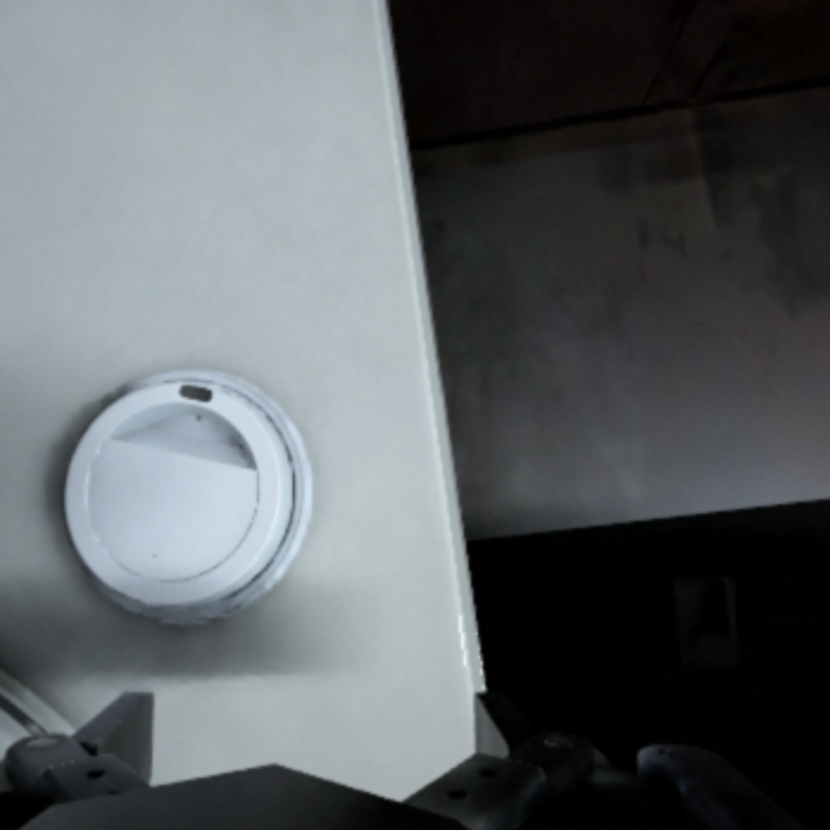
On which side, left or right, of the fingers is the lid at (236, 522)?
Left.

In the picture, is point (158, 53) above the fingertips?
Yes.

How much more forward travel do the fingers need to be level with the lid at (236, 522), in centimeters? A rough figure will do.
6 centimeters.

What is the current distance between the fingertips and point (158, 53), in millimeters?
261 millimeters.

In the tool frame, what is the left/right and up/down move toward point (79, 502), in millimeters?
84 millimeters left / 52 millimeters up.

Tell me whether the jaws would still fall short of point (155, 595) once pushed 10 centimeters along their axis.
No.

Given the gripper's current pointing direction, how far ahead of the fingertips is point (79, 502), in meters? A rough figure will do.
0.06 meters.

